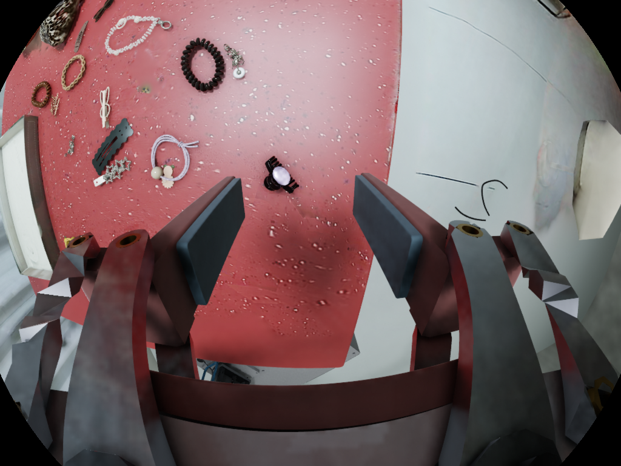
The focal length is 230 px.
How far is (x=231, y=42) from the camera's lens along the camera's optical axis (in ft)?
0.60

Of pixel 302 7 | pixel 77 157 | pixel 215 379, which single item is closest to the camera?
pixel 302 7

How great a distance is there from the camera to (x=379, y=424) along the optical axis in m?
0.02

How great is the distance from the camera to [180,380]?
0.063 ft

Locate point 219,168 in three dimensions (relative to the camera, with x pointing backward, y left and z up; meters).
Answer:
(-0.233, 0.098, 0.069)

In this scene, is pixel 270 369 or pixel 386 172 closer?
pixel 386 172

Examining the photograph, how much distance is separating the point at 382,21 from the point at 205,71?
0.669 ft

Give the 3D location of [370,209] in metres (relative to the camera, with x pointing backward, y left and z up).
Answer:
(-0.082, -0.022, 0.008)

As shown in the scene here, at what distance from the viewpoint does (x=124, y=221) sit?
0.24 meters

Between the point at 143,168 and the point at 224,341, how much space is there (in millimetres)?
277

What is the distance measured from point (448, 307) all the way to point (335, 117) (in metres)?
0.22

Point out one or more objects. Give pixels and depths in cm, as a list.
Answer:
- black scalloped snap clip [117, 143]: 20.2 cm
- white bead strap [153, 20]: 14.9 cm
- black coil hair tie [193, 81]: 18.6 cm
- purple hair tie [168, 177]: 22.8 cm
- silver star hair clip [105, 178]: 21.3 cm

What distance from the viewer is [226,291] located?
0.29 meters

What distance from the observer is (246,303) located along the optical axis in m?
0.30

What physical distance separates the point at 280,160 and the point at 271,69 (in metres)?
0.10

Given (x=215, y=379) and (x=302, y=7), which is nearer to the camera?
(x=302, y=7)

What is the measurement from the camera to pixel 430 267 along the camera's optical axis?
4.7 cm

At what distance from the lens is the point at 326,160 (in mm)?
239
